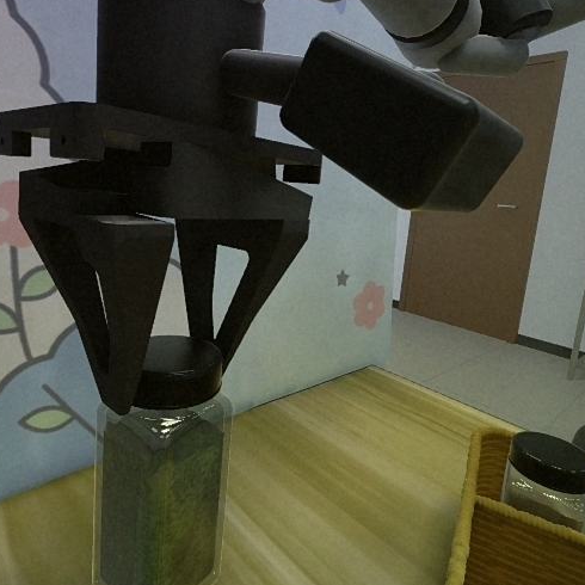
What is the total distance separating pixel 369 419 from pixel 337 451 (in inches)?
3.27

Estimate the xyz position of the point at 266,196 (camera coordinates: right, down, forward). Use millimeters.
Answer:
(-9, -35, 150)

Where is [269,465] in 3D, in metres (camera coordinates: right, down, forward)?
(-0.023, 0.159, 0.410)

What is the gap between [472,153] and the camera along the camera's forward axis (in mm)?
81

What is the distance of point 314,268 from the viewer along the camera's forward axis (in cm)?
55.6

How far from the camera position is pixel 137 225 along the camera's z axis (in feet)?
0.36

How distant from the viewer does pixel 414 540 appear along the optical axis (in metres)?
0.34

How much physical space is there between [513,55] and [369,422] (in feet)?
1.31

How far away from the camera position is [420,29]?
0.978 feet

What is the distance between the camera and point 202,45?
0.12m

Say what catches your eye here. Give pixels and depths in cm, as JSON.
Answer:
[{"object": "green herb jar", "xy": [142, 504], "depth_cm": 15.7}, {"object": "spice jar", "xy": [519, 494], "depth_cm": 26.7}]

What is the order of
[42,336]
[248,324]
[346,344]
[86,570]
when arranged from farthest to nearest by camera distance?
[346,344], [42,336], [86,570], [248,324]

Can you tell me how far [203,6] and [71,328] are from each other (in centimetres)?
30.2

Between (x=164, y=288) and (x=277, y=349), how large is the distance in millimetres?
182

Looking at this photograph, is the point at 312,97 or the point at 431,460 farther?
the point at 431,460

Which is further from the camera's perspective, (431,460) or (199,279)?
(431,460)

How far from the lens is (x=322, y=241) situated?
0.56 m

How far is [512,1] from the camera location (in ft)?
1.18
